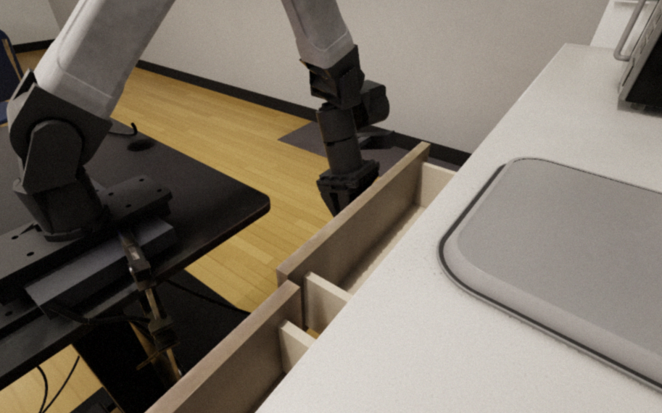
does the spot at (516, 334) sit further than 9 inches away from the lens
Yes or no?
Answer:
Yes
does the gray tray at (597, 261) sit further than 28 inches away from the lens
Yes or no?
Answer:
No
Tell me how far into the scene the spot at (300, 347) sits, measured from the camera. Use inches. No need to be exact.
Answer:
Looks like 14 inches.
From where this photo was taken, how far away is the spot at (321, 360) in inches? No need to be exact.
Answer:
The spot at (321, 360) sits about 10 inches away.
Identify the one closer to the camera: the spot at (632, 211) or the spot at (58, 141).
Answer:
Going with the spot at (58, 141).
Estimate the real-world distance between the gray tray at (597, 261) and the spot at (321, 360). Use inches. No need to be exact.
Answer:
Around 11 inches.
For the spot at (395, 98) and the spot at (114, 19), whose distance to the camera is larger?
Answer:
The spot at (395, 98) is farther.
